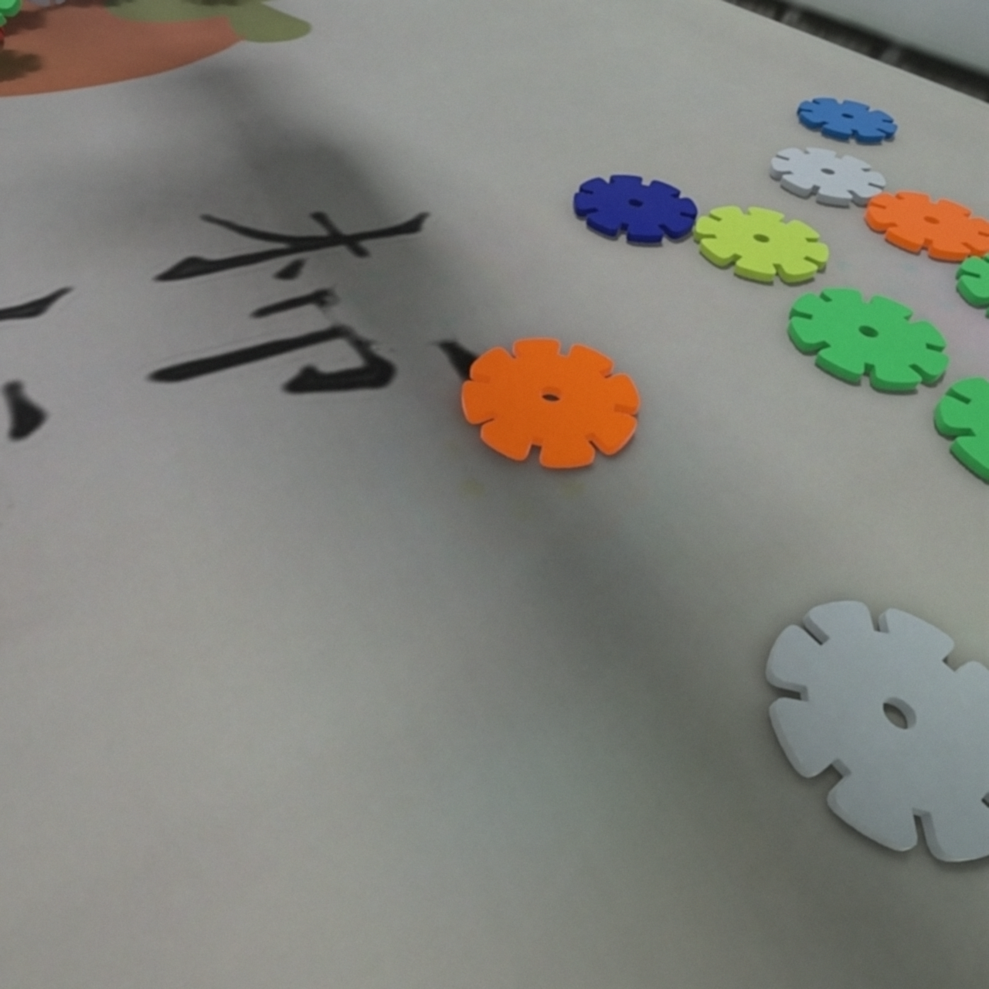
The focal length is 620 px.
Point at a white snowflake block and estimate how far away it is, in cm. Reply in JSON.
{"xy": [841, 718], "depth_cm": 8.1}
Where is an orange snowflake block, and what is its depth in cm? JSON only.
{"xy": [504, 393], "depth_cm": 11.6}
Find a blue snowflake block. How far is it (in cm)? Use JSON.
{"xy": [609, 212], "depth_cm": 16.2}
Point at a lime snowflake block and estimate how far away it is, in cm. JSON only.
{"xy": [757, 243], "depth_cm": 15.7}
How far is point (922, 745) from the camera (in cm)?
7.9
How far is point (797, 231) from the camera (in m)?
0.162
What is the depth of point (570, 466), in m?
0.108
